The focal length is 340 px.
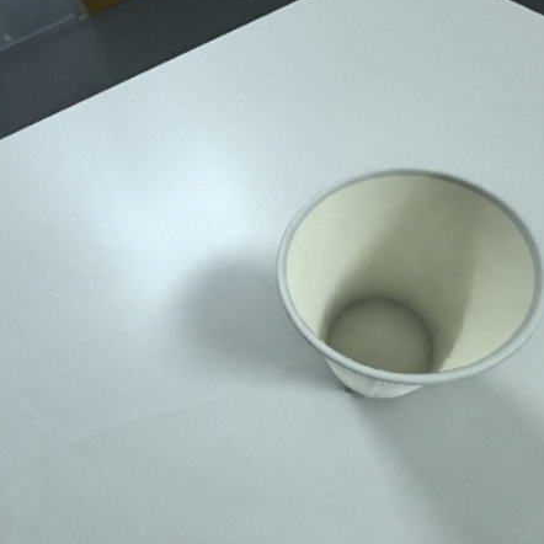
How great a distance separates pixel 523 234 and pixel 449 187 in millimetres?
29

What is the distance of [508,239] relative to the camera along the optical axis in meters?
0.109

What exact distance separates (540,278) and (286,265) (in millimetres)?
74

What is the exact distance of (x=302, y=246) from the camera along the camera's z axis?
5.16 inches

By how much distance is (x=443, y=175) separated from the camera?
0.121 m

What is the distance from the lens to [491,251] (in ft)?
0.388

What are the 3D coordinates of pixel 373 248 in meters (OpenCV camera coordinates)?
(0.053, -0.010, 0.158)

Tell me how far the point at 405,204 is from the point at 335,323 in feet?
0.252

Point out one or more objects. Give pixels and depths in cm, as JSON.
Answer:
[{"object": "white cup", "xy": [379, 254], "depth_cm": 16.1}]

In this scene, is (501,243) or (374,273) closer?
(501,243)

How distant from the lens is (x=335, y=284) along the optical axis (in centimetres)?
17.0

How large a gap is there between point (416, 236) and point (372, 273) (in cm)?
3.3

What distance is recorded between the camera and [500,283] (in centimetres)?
11.4

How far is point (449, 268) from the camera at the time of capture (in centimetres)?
14.3

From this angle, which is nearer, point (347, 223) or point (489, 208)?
point (489, 208)

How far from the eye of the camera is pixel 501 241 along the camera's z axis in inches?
4.44

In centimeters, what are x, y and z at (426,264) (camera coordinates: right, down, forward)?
(7.6, -0.2, 15.3)

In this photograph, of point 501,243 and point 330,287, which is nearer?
point 501,243
